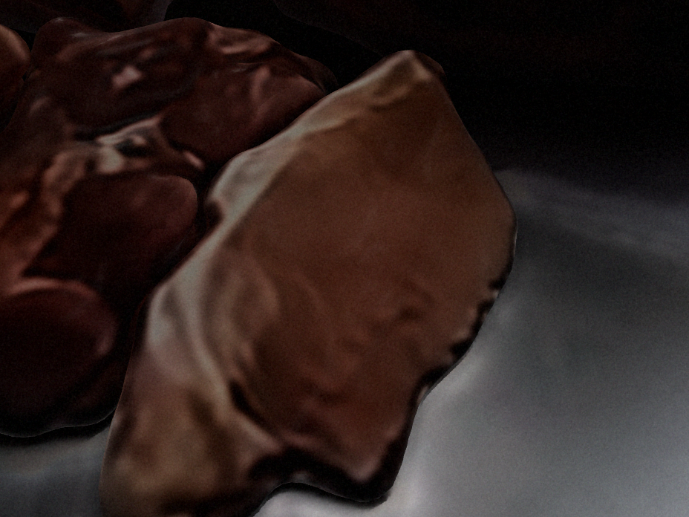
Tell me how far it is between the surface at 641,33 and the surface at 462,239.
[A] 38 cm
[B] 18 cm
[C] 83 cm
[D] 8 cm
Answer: [D] 8 cm
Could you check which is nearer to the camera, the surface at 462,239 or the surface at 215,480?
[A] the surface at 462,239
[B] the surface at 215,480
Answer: [B] the surface at 215,480
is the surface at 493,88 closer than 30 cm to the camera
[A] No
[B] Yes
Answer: [B] Yes
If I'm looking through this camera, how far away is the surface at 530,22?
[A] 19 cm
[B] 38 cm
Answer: [A] 19 cm
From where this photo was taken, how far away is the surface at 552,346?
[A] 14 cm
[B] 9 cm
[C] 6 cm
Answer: [A] 14 cm
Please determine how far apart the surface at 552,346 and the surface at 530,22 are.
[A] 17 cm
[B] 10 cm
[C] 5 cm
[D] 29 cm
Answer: [B] 10 cm
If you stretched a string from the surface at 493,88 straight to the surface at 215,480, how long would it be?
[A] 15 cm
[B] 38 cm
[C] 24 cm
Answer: [A] 15 cm
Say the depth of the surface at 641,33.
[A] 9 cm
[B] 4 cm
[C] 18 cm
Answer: [C] 18 cm
